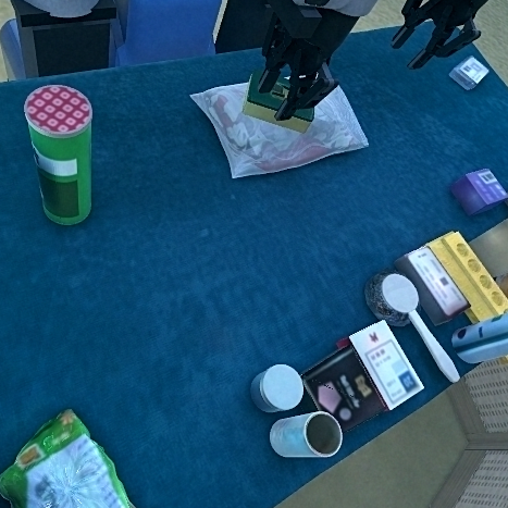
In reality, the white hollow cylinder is 0.045 meters wide.
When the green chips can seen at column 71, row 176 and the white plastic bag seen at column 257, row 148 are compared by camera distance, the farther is the white plastic bag.
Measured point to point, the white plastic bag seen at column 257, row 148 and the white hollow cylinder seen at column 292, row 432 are 0.423 meters apart.
